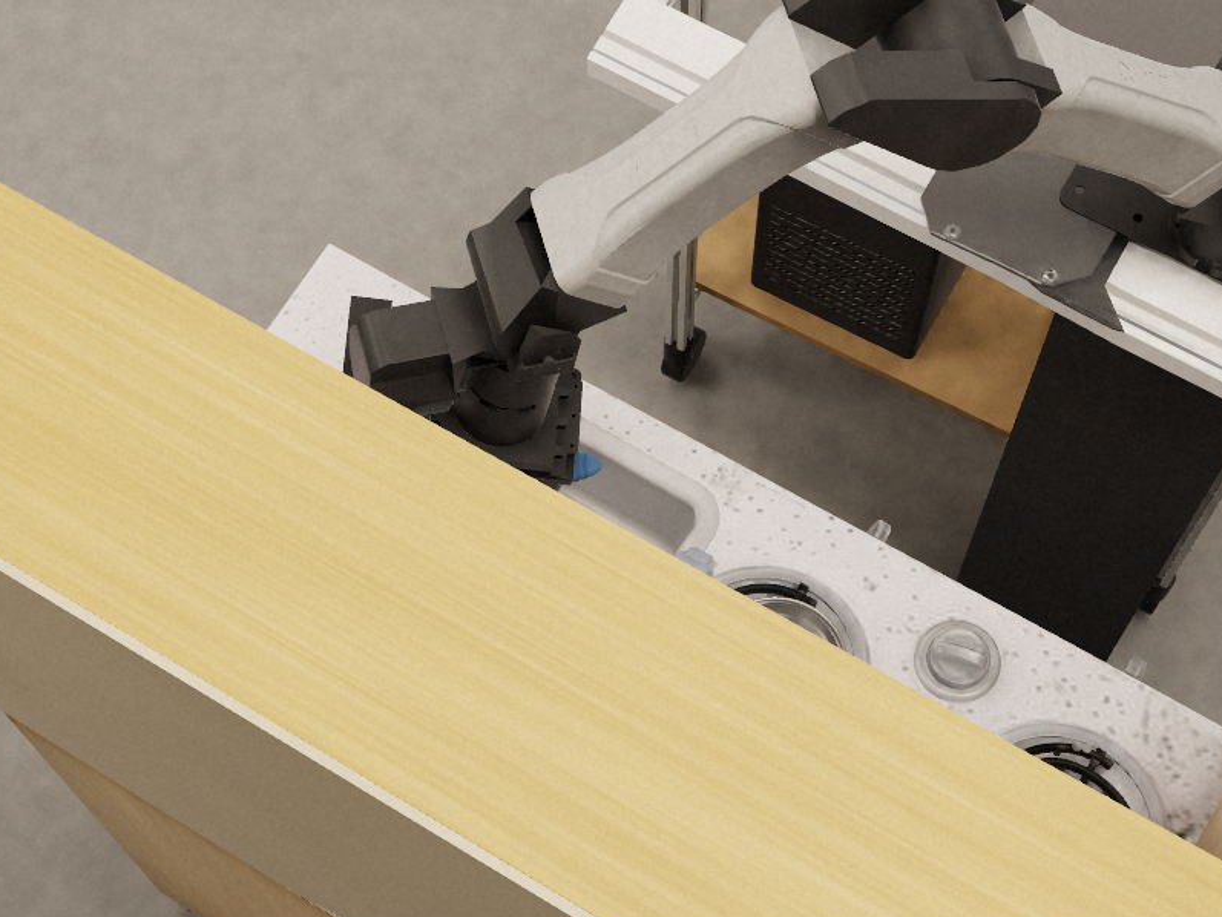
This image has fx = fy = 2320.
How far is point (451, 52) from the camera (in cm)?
235.6
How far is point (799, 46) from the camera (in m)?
1.124
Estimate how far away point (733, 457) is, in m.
2.182
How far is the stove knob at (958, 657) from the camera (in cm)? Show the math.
Physical size ≈ 3.8 cm
Opposite edges: (927, 657), (990, 657)
Size in the image = 990 − 927 = 63 px
Depth = focal length × physical size ÷ size in the image = 2320 × 3.8 ÷ 63 = 139.9 cm
